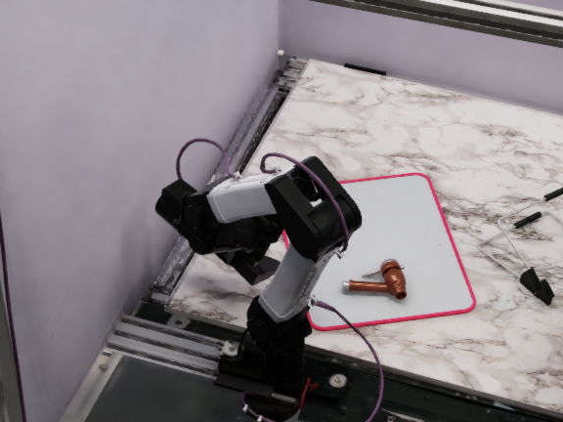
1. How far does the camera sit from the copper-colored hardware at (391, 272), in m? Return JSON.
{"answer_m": 3.34}
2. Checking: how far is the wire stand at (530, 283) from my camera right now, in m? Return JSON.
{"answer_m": 3.35}
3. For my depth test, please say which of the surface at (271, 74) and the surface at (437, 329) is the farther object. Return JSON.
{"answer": "surface at (271, 74)"}
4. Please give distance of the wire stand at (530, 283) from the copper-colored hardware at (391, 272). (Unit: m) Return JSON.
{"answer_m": 0.23}
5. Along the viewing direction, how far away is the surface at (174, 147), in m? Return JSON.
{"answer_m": 3.40}
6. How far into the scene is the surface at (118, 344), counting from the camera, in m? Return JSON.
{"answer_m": 3.26}
